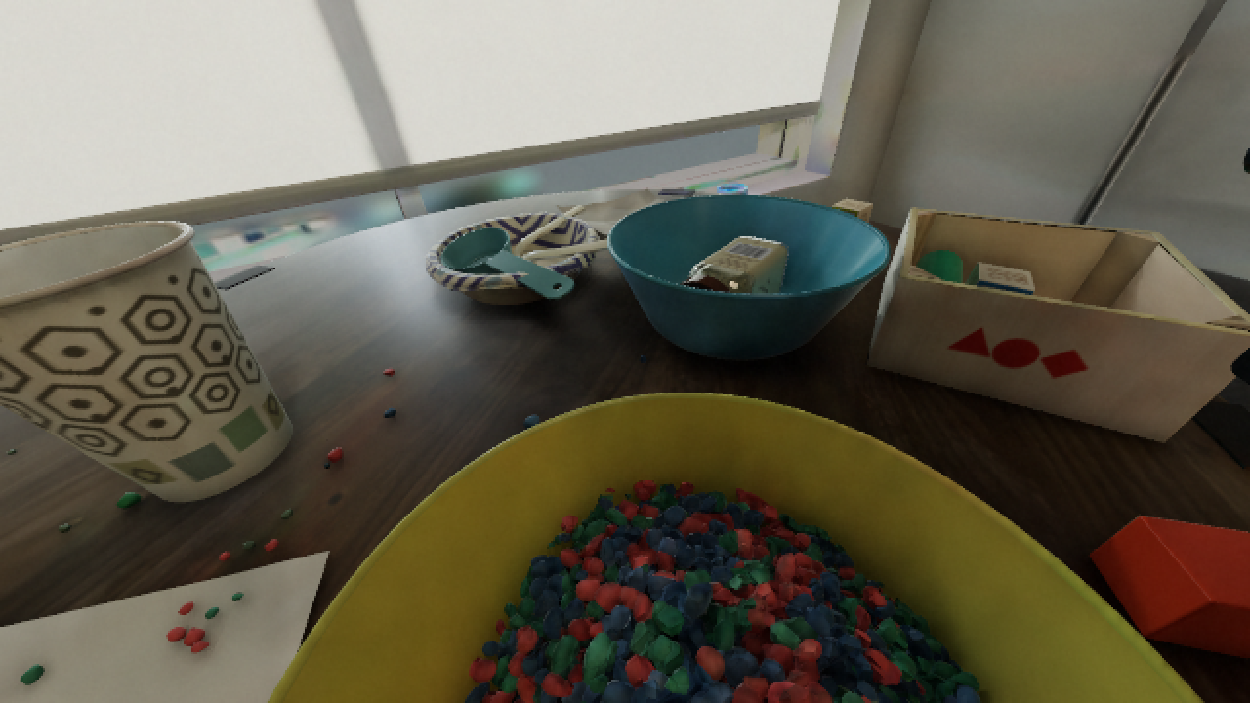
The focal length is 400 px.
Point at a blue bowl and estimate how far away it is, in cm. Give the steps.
Pixel: (766, 323)
Edge pixels: (625, 278), (873, 278)
Apparent span = 873 − 625 = 248 px
Physical span ≈ 13.3 cm
Depth = focal length × physical span ÷ apparent span = 400 × 13.3 ÷ 248 = 21.5 cm
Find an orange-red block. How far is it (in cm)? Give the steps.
Pixel: (1163, 573)
Edge pixels: (1164, 642), (1182, 521)
Apparent span = √((1182 − 1164)² + (642 − 521)²) = 122 px
Physical span ≈ 4.0 cm
Depth = focal length × physical span ÷ apparent span = 400 × 4.0 ÷ 122 = 13.1 cm
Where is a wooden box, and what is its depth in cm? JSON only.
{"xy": [1127, 358], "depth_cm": 18.9}
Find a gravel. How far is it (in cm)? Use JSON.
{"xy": [666, 651], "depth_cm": 9.3}
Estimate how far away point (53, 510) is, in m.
0.200
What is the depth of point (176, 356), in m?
0.169
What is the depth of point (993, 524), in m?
0.103
